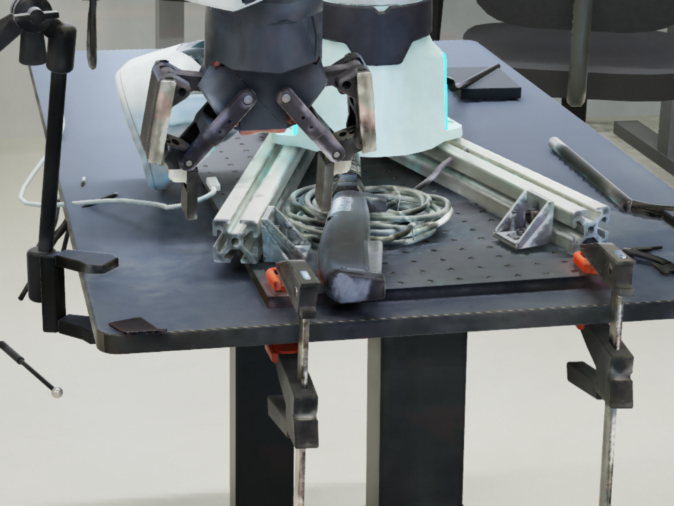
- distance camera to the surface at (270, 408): 1.52 m.
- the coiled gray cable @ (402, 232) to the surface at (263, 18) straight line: 0.48 m.
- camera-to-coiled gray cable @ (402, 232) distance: 1.55 m.
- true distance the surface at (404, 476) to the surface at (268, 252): 0.23 m.
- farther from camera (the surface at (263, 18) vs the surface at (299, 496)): The surface at (299, 496).
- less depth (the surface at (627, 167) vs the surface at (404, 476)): The surface at (404, 476).
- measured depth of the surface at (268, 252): 1.52 m.
